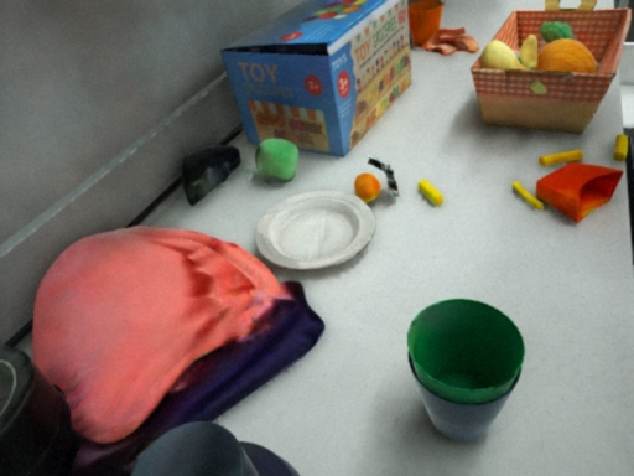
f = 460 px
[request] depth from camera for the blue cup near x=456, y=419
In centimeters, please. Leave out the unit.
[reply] 33.0
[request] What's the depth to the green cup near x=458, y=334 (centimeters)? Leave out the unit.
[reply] 37.1
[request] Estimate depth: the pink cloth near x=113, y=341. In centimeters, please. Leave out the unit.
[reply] 44.4
